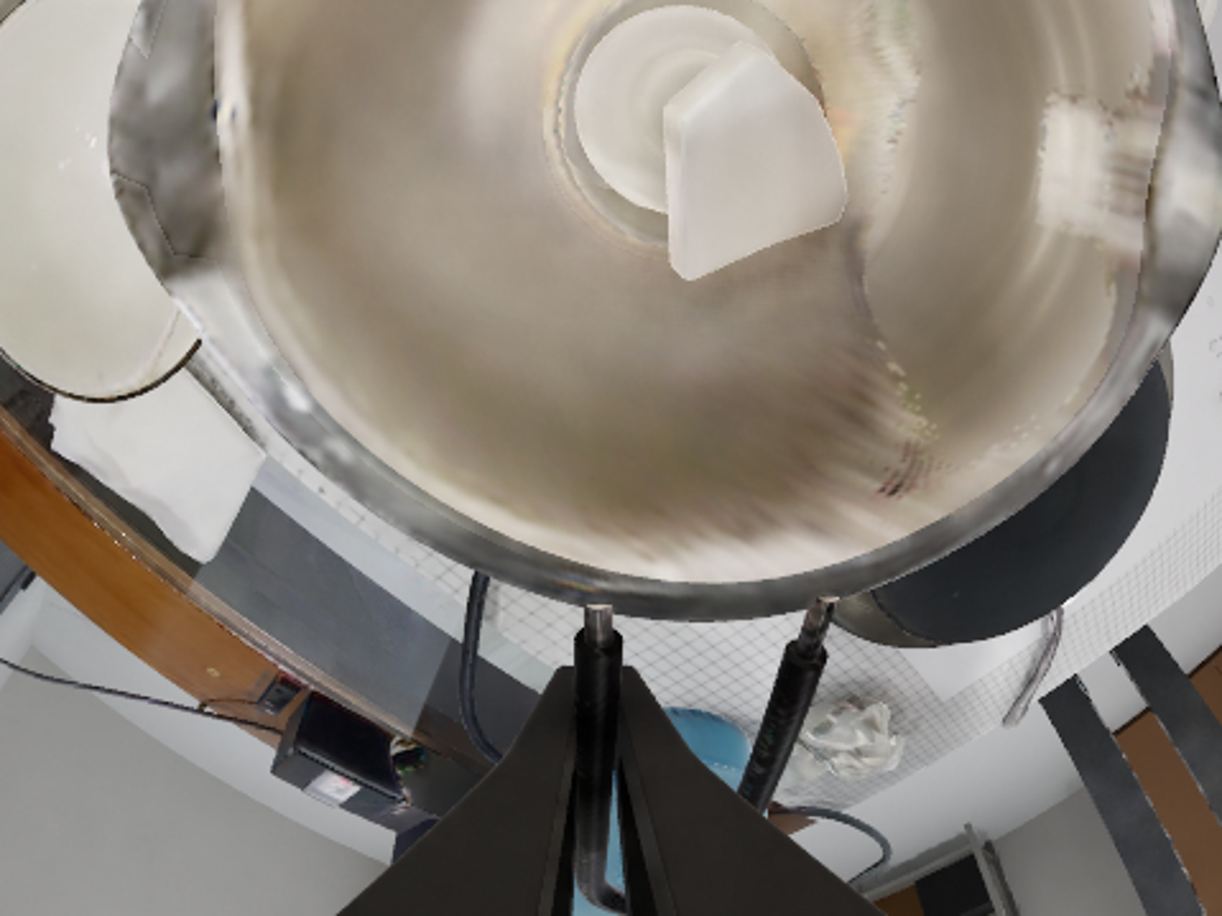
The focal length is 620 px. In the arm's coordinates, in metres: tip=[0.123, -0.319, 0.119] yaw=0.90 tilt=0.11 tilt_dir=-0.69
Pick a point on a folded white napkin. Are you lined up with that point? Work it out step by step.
Folded white napkin: at (190, 473)
Where the gripper would land: (592, 417)
Error right in the image ≈ -0.153 m
Error up in the image ≈ -0.017 m
Image right, in the arm's axes = (cos(yaw), sin(yaw)) = (cos(0.90), sin(0.90)) = (0.622, 0.783)
Image up, in the arm's axes = (-sin(yaw), cos(yaw)) = (-0.783, 0.622)
Move = error right × image right + error up × image up = -0.153 × (0.622, 0.783) + (-0.017) × (-0.783, 0.622) = (-0.082, -0.130) m
Goal = tip + move = (0.123, -0.319) + (-0.082, -0.130) = (0.041, -0.449) m
Distance to move = √((-0.082)² + (-0.130)²) = 0.154 m
Lined up (within 0.02 m)? 0.154 ≥ 0.02, so no
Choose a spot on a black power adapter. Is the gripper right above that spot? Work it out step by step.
Black power adapter: at (360, 751)
Where the gripper would land: (592, 417)
Error right in the image ≈ -0.113 m
Error up in the image ≈ -0.165 m
Image right, in the arm's axes = (cos(yaw), sin(yaw)) = (cos(0.90), sin(0.90)) = (0.622, 0.783)
Image up, in the arm's axes = (-sin(yaw), cos(yaw)) = (-0.783, 0.622)
Move = error right × image right + error up × image up = -0.113 × (0.622, 0.783) + (-0.165) × (-0.783, 0.622) = (0.059, -0.191) m
Goal = tip + move = (0.123, -0.319) + (0.059, -0.191) = (0.182, -0.510) m
Distance to move = √(0.059² + (-0.191)²) = 0.200 m
Lined up (within 0.02 m)? 0.200 ≥ 0.02, so no
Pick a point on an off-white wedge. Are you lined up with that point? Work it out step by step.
Off-white wedge: at (738, 195)
Where the gripper would land: (592, 417)
Error right in the image ≈ 0.021 m
Error up in the image ≈ 0.080 m
Image right, in the arm's axes = (cos(yaw), sin(yaw)) = (cos(0.90), sin(0.90)) = (0.622, 0.783)
Image up, in the arm's axes = (-sin(yaw), cos(yaw)) = (-0.783, 0.622)
Move = error right × image right + error up × image up = 0.021 × (0.622, 0.783) + 0.080 × (-0.783, 0.622) = (-0.050, 0.066) m
Goal = tip + move = (0.123, -0.319) + (-0.050, 0.066) = (0.073, -0.253) m
Distance to move = √((-0.050)² + 0.066²) = 0.083 m
Lined up (within 0.02 m)? 0.083 ≥ 0.02, so no
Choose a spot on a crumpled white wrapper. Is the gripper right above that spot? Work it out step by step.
Crumpled white wrapper: at (843, 731)
Where the gripper would land: (592, 417)
Error right in the image ≈ 0.118 m
Error up in the image ≈ -0.152 m
Image right, in the arm's axes = (cos(yaw), sin(yaw)) = (cos(0.90), sin(0.90)) = (0.622, 0.783)
Image up, in the arm's axes = (-sin(yaw), cos(yaw)) = (-0.783, 0.622)
Move = error right × image right + error up × image up = 0.118 × (0.622, 0.783) + (-0.152) × (-0.783, 0.622) = (0.192, -0.002) m
Goal = tip + move = (0.123, -0.319) + (0.192, -0.002) = (0.315, -0.321) m
Distance to move = √(0.192² + (-0.002)²) = 0.192 m
Lined up (within 0.02 m)? 0.192 ≥ 0.02, so no
